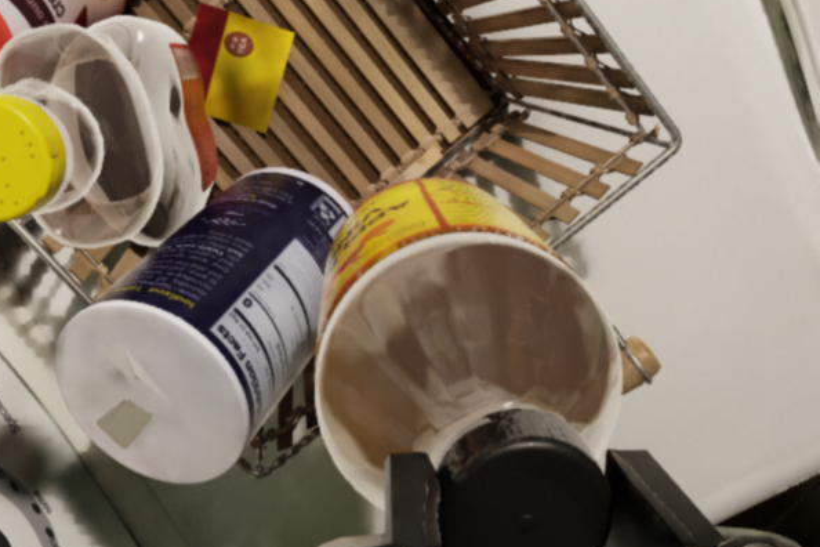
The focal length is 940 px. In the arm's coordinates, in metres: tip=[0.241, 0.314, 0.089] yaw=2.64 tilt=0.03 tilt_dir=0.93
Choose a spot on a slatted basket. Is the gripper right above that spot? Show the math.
Slatted basket: pixel (417, 78)
Where the gripper would land: (474, 388)
Error right in the image ≈ 0.007 m (as if seen from straight overhead; perspective puts the point's pixel left of the landing spot)
Error up in the image ≈ 0.062 m
Image right, in the arm's axes = (cos(yaw), sin(yaw)) = (cos(2.64), sin(2.64)) = (-0.877, 0.481)
Image up, in the arm's axes = (-sin(yaw), cos(yaw)) = (-0.481, -0.877)
Move = error right · image right + error up · image up = 0.007 · (-0.877, 0.481) + 0.062 · (-0.481, -0.877) = (-0.036, -0.051) m
Goal = tip + move = (0.241, 0.314) + (-0.036, -0.051) = (0.205, 0.263) m
Length of the move = √((-0.036)² + (-0.051)²) = 0.062 m
Lined up (within 0.02 m)? 0.062 ≥ 0.02, so no
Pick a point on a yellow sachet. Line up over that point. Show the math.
Yellow sachet: pixel (224, 42)
Where the gripper would land: (474, 388)
Error right in the image ≈ -0.094 m
Error up in the image ≈ 0.081 m
Image right, in the arm's axes = (cos(yaw), sin(yaw)) = (cos(2.64), sin(2.64)) = (-0.877, 0.481)
Image up, in the arm's axes = (-sin(yaw), cos(yaw)) = (-0.481, -0.877)
Move = error right · image right + error up · image up = -0.094 · (-0.877, 0.481) + 0.081 · (-0.481, -0.877) = (0.043, -0.116) m
Goal = tip + move = (0.241, 0.314) + (0.043, -0.116) = (0.284, 0.198) m
Length of the move = √(0.043² + (-0.116)²) = 0.124 m
Lined up to begin with (within 0.02 m)? 0.124 ≥ 0.02, so no
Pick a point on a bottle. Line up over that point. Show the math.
Bottle: pixel (413, 314)
Where the gripper would land: (474, 388)
Error right in the image ≈ -0.017 m
Error up in the image ≈ 0.026 m
Image right, in the arm's axes = (cos(yaw), sin(yaw)) = (cos(2.64), sin(2.64)) = (-0.877, 0.481)
Image up, in the arm's axes = (-sin(yaw), cos(yaw)) = (-0.481, -0.877)
Move = error right · image right + error up · image up = -0.017 · (-0.877, 0.481) + 0.026 · (-0.481, -0.877) = (0.002, -0.031) m
Goal = tip + move = (0.241, 0.314) + (0.002, -0.031) = (0.243, 0.283) m
Length of the move = √(0.002² + (-0.031)²) = 0.031 m
Lined up to begin with (within 0.02 m)? 0.031 ≥ 0.02, so no
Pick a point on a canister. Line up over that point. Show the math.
Canister: pixel (187, 365)
Where the gripper would land: (474, 388)
Error right in the image ≈ -0.090 m
Error up in the image ≈ -0.036 m (as if seen from straight overhead; perspective puts the point's pixel above the landing spot)
Image right, in the arm's axes = (cos(yaw), sin(yaw)) = (cos(2.64), sin(2.64)) = (-0.877, 0.481)
Image up, in the arm's axes = (-sin(yaw), cos(yaw)) = (-0.481, -0.877)
Move = error right · image right + error up · image up = -0.090 · (-0.877, 0.481) + (-0.036) · (-0.481, -0.877) = (0.096, -0.012) m
Goal = tip + move = (0.241, 0.314) + (0.096, -0.012) = (0.337, 0.302) m
Length of the move = √(0.096² + (-0.012)²) = 0.097 m
Lined up to begin with (within 0.02 m)? 0.097 ≥ 0.02, so no
